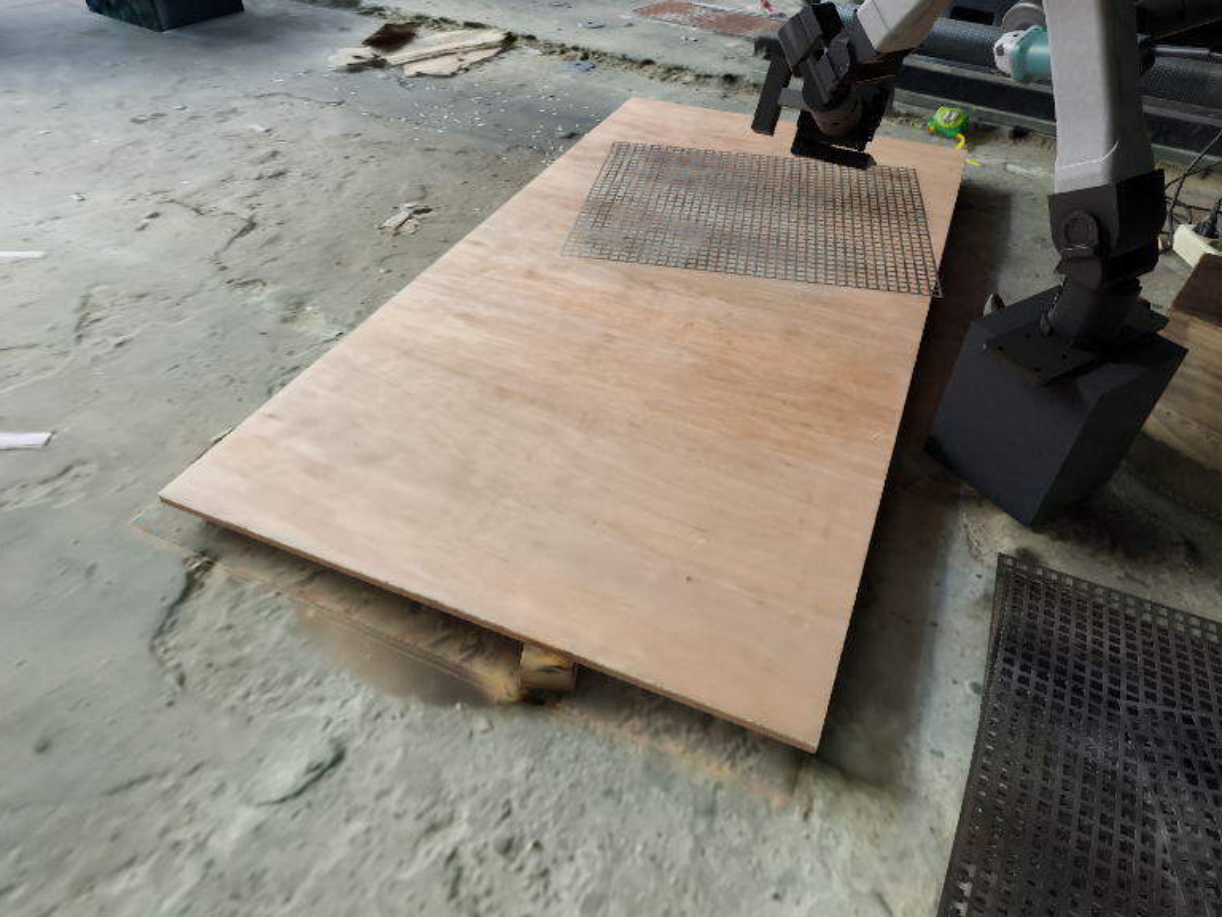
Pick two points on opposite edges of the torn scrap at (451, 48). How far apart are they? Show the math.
Real size ≈ 39.6 cm
Opposite edges: (343, 48), (511, 48)
Apparent size = 511 − 343 = 168 px
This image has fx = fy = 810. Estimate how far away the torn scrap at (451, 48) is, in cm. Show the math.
Distance = focal length × real size ÷ apparent size = 810 × 39.6 ÷ 168 = 190.9 cm
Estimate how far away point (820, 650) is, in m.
0.660
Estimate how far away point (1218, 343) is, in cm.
83.9
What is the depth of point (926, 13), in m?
0.805
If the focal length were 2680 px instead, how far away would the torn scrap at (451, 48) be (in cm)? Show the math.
Distance = focal length × real size ÷ apparent size = 2680 × 39.6 ÷ 168 = 631.7 cm
